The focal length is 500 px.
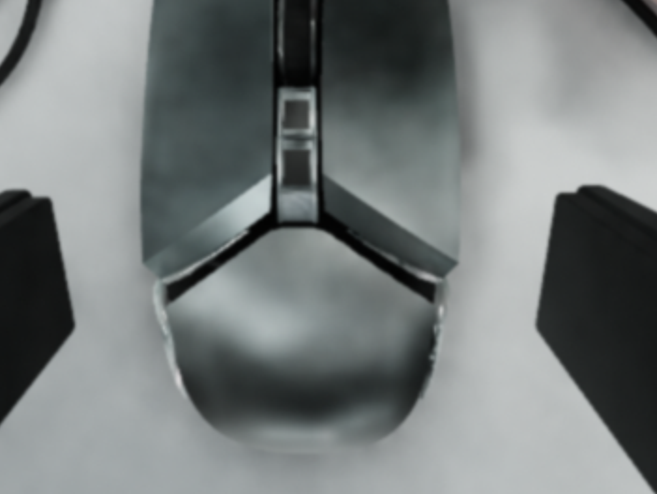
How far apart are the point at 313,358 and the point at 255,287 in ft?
0.059

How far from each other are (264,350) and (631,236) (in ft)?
0.214

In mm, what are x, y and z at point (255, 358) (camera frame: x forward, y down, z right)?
(100, 21, -15)

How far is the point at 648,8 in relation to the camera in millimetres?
117

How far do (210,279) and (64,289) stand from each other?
0.027 m

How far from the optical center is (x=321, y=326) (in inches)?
3.82

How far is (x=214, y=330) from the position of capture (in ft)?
0.324

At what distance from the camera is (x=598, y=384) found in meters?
0.064

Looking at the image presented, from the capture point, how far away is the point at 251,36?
3.61 inches

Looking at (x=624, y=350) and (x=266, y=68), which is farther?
(x=266, y=68)

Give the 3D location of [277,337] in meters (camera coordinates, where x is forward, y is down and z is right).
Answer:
(0.098, 0.017, -0.010)

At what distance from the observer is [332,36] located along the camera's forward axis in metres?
0.091

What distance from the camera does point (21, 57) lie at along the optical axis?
0.115 meters

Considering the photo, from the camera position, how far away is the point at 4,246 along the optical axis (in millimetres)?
60

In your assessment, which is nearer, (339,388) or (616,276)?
(616,276)

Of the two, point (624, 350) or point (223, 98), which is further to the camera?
point (223, 98)

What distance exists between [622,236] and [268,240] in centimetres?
5.7

